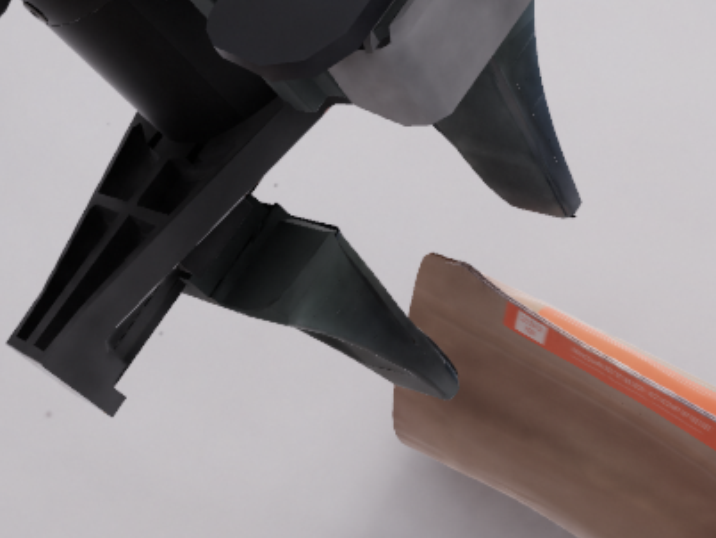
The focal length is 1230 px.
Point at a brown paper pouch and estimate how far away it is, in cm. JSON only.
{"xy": [545, 405], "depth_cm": 33.8}
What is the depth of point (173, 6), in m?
0.216
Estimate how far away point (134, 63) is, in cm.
22.6
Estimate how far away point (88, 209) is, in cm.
25.6
